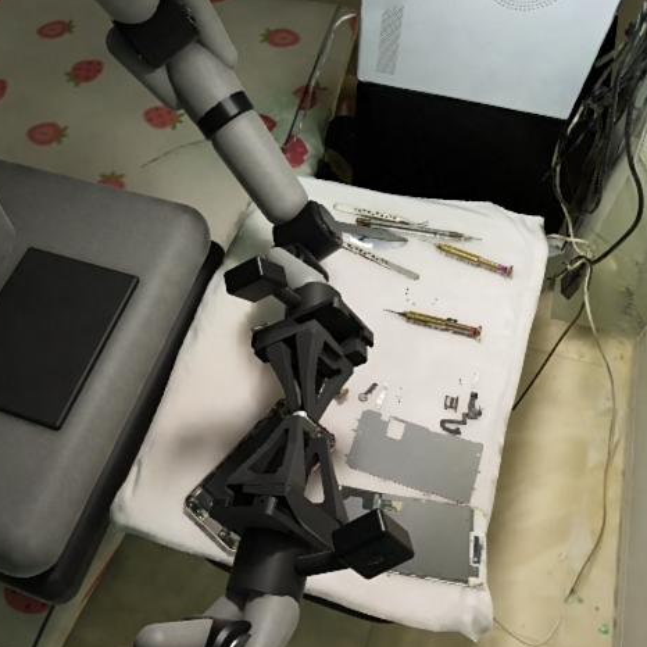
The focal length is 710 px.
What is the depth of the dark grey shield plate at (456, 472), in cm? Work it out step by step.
Actual size ≈ 12.9 cm
Edge pixels: (354, 438), (477, 476)
Size in the image = √((477 − 354)² + (476 − 438)²) = 129 px
Depth = focal length × actual size / size in the image = 710 × 12.9 / 129 = 71.0 cm
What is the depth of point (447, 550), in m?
0.684
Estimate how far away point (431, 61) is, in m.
0.851
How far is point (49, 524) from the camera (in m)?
0.695
